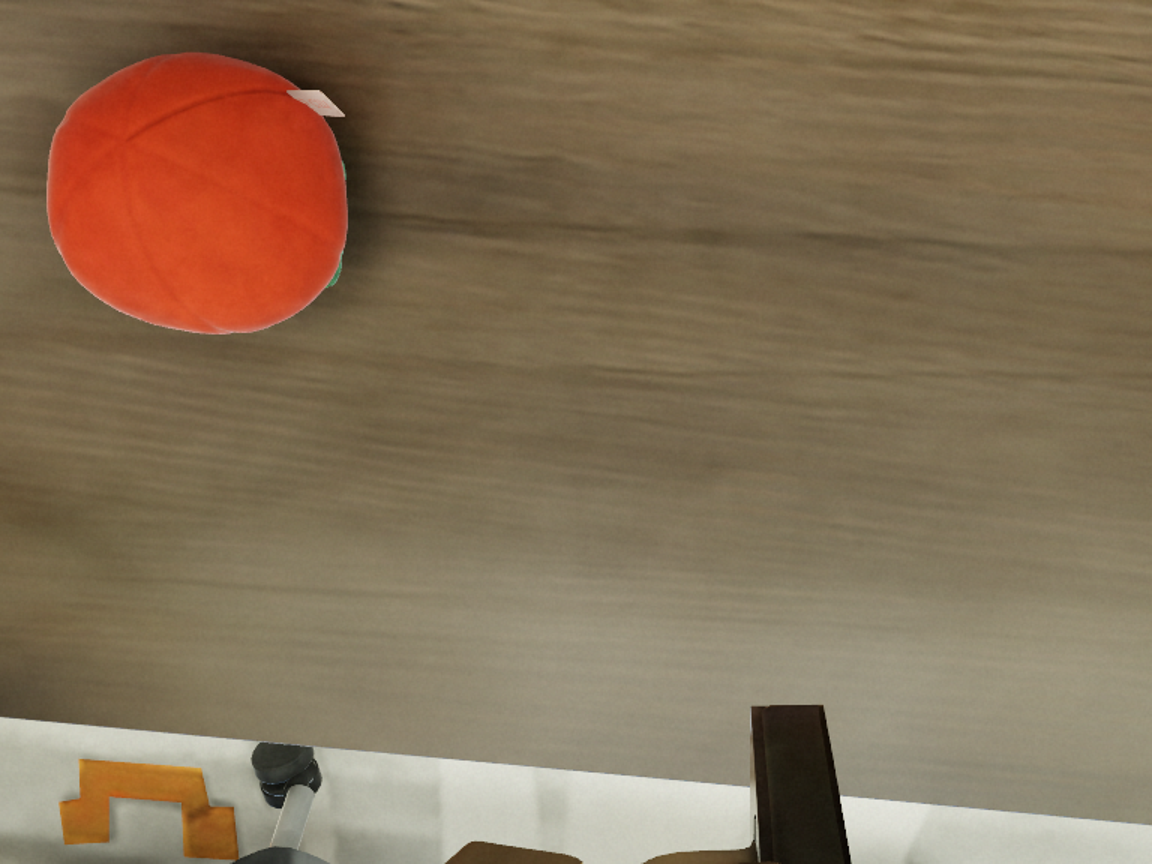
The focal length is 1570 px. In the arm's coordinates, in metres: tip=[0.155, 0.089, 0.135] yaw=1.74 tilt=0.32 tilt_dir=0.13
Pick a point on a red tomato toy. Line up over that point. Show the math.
Red tomato toy: at (179, 171)
Going straight down, the gripper lands at: (882, 168)
Error right in the image ≈ -0.125 m
Error up in the image ≈ 0.018 m
Image right, in the arm's axes = (cos(yaw), sin(yaw)) = (cos(1.74), sin(1.74)) = (-0.168, 0.986)
Image up, in the arm's axes = (-sin(yaw), cos(yaw)) = (-0.986, -0.168)
Move = error right * image right + error up * image up = -0.125 * (-0.168, 0.986) + 0.018 * (-0.986, -0.168) = (0.003, -0.126) m
New position = tip + move = (0.155, 0.089) + (0.003, -0.126) = (0.158, -0.037) m
Length of the move = sqrt(0.003^2 + (-0.126)^2) = 0.126 m
Lined up before the move (within 0.02 m)? 0.126 >= 0.02, so no
